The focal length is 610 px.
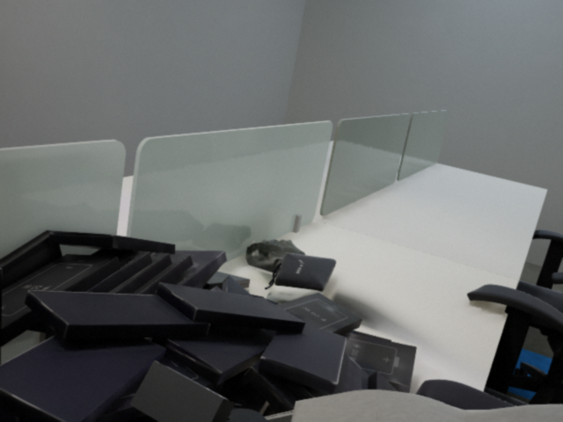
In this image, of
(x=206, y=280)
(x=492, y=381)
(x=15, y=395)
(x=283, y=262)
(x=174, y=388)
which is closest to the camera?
(x=174, y=388)

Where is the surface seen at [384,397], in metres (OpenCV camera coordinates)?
(0.075, 0.135, 0.440)

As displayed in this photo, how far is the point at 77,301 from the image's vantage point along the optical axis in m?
0.667

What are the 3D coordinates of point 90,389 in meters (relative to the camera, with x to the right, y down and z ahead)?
(-0.174, 0.163, 0.552)

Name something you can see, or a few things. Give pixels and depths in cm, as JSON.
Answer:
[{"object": "flat black box", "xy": [142, 312], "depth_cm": 69.7}]

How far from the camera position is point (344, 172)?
76.50 inches

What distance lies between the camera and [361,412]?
0.418 metres

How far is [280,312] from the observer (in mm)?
849

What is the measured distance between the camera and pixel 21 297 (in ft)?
2.341

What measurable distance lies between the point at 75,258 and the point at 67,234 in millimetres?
38

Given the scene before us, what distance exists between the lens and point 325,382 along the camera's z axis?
70.4cm

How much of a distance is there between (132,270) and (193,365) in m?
0.187

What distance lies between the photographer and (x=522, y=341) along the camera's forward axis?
1355mm

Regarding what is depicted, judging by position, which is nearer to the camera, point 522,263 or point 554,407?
point 554,407

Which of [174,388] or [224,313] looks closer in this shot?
[174,388]

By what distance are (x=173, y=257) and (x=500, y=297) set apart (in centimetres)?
77.9

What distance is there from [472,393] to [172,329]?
47.4 cm

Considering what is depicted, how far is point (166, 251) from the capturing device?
3.032 ft
